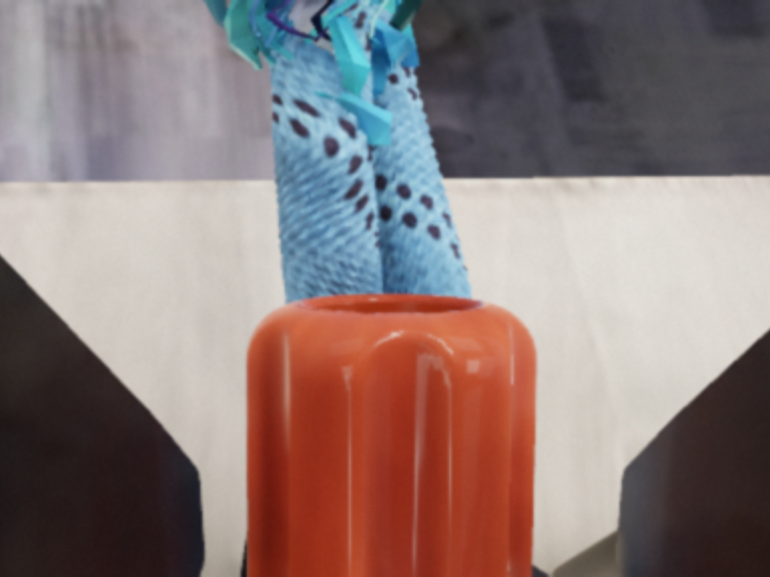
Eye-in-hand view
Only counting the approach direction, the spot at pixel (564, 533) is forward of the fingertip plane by 7.7 cm.
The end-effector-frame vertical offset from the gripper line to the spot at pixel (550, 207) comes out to 1.6 cm up.
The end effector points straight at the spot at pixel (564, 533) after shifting 3.6 cm to the right and 4.9 cm down.
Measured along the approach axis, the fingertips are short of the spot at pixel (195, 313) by 8.3 cm.
